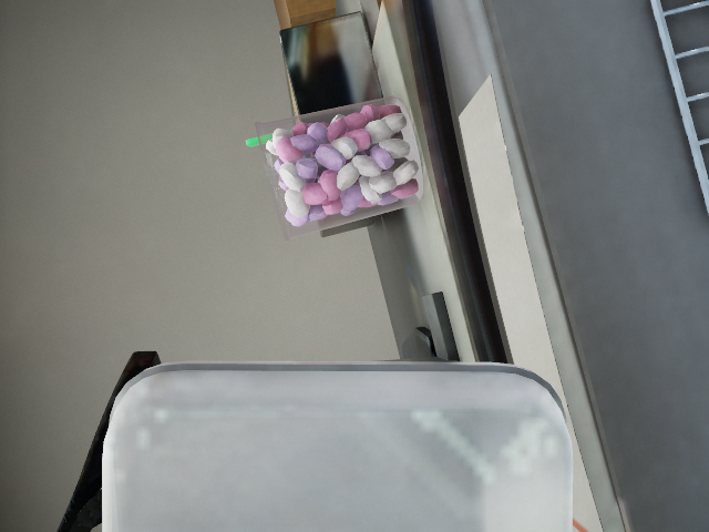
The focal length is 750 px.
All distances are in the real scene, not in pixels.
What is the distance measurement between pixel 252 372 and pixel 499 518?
35mm

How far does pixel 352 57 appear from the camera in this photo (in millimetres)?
715

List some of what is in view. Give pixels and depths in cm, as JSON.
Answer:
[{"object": "glass-topped case", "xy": [487, 335], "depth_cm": 52.3}]

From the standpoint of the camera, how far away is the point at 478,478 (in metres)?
0.089

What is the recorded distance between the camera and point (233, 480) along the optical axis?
0.088m

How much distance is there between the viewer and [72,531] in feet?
1.148

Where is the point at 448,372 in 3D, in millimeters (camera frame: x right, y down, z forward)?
(12, 14, 99)

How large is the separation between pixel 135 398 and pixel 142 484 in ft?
0.033

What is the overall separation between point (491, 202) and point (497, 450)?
1.264 feet

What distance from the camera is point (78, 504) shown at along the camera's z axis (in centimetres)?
69.9

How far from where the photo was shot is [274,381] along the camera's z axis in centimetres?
9.4

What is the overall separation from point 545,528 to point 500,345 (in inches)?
17.32

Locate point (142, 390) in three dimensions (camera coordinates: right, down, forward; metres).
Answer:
(-0.026, 0.015, 0.093)

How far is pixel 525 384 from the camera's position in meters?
0.096

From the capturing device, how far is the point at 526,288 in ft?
1.400
